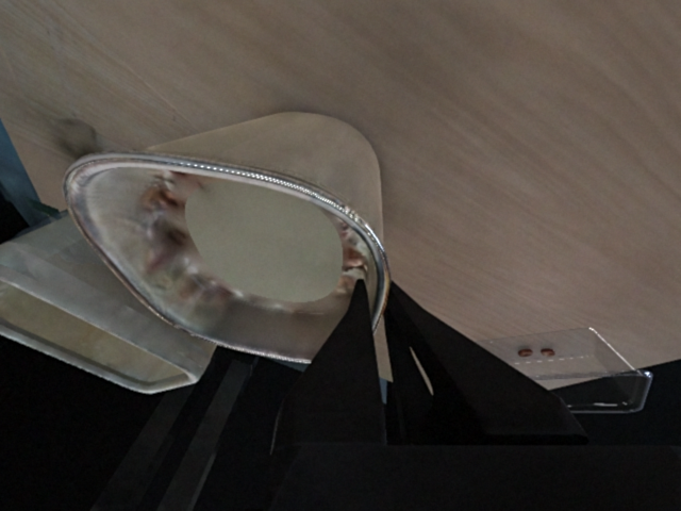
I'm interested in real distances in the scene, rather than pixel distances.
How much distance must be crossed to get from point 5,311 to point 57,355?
0.056 metres

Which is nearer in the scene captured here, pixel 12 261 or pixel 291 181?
pixel 291 181

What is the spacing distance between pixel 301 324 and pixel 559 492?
0.546 feet

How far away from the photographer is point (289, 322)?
19.1cm

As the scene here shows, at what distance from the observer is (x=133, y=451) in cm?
43.6

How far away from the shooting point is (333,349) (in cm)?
6.1

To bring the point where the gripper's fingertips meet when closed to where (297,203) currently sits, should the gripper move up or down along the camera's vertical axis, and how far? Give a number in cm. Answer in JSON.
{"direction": "up", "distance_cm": 4.2}

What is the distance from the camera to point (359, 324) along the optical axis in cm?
7.3

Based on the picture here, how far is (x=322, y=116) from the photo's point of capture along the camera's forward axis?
0.583 feet

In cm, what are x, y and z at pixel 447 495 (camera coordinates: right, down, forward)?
(1.6, 3.6, 3.6)

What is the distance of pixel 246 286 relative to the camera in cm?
18.1

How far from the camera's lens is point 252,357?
598 millimetres

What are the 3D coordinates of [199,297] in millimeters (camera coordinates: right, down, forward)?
(-106, 32, 180)

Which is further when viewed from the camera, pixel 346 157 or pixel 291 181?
pixel 346 157

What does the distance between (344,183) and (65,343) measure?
1.082ft

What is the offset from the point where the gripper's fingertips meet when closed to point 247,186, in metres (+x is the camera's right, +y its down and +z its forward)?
(-0.062, -0.050, 0.000)

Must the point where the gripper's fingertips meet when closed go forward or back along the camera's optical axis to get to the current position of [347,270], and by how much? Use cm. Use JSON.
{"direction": "forward", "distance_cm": 3.1}

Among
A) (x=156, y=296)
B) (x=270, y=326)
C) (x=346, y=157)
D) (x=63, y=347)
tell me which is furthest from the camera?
(x=63, y=347)

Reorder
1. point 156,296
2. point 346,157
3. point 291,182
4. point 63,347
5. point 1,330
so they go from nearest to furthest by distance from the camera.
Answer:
point 291,182 → point 346,157 → point 156,296 → point 1,330 → point 63,347

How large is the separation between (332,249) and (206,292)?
0.112 m

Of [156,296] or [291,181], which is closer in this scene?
[291,181]

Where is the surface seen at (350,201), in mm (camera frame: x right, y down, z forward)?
(4, -20, 89)

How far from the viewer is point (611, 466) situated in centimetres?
3.8

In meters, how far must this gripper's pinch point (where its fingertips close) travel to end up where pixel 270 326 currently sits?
0.106

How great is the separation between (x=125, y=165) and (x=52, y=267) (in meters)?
0.131

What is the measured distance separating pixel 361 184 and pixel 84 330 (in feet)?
1.079

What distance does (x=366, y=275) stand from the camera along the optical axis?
0.143 metres
